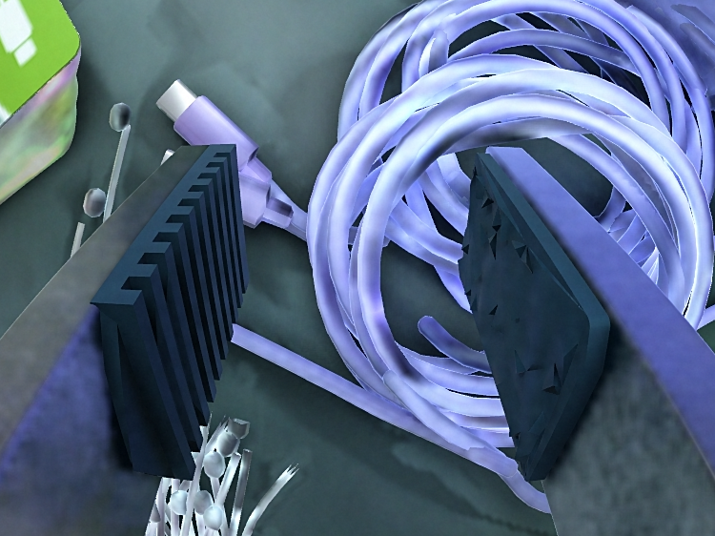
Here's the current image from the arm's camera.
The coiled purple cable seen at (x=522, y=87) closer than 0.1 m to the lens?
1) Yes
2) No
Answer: 1
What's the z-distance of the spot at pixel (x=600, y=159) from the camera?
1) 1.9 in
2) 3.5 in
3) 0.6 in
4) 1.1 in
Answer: 2
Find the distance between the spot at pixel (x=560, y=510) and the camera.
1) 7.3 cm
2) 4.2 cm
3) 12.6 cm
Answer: 2
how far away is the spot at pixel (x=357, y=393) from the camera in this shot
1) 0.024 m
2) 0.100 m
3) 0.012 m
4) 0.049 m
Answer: 2
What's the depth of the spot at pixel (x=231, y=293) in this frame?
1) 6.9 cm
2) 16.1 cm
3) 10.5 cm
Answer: 1
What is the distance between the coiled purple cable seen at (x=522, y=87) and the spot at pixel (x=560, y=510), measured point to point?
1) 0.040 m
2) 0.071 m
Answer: 2
